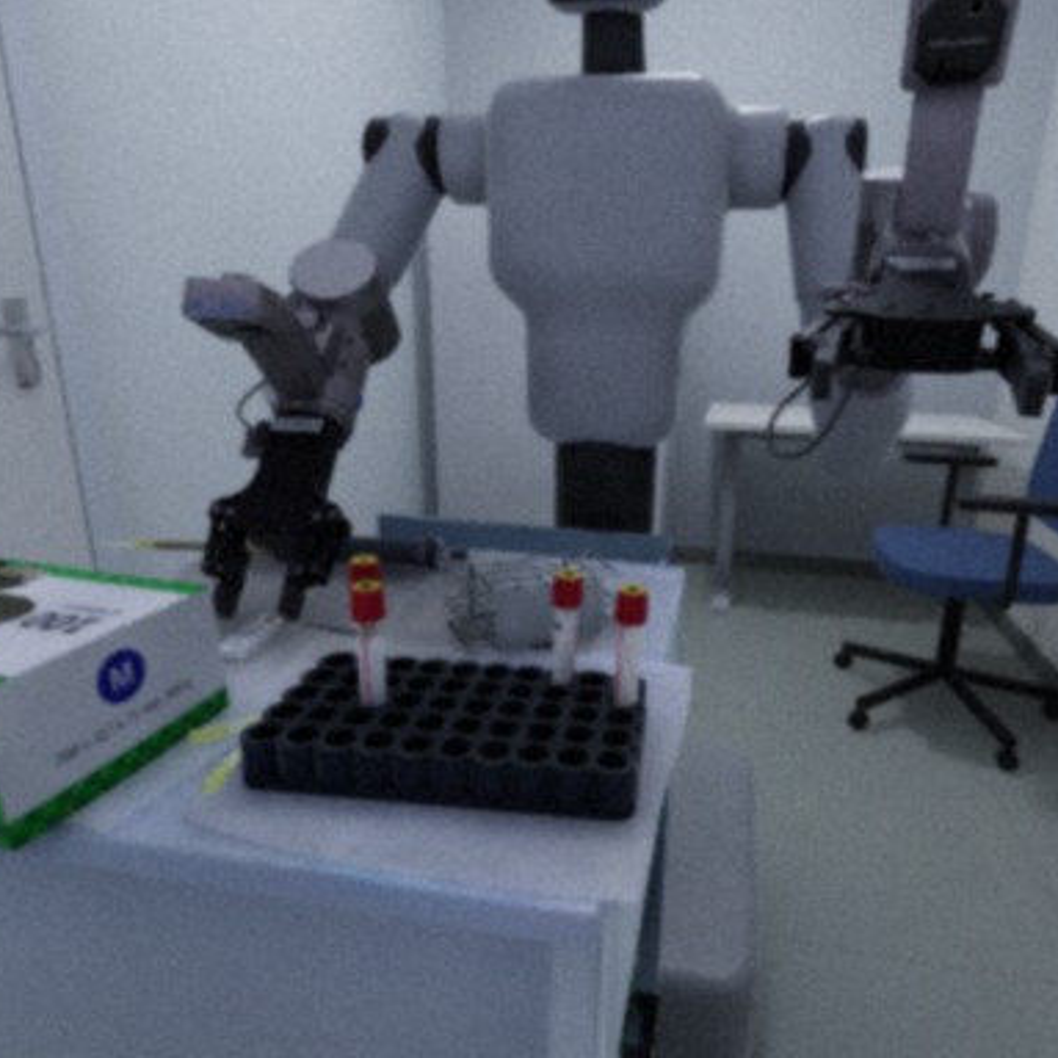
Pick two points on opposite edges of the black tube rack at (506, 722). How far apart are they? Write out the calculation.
Physical size ≈ 18.7 cm
Edges: (262, 717), (643, 750)
Size in the image = √((643 − 262)² + (750 − 717)²) = 382 px
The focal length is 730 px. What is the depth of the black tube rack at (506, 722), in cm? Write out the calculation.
Depth = focal length × physical size / size in the image = 730 × 18.7 / 382 = 35.7 cm
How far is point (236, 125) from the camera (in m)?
1.647
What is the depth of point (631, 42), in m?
0.755
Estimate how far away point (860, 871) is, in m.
1.380
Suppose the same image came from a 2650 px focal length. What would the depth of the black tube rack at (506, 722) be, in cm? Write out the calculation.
Depth = focal length × physical size / size in the image = 2650 × 18.7 / 382 = 129.7 cm
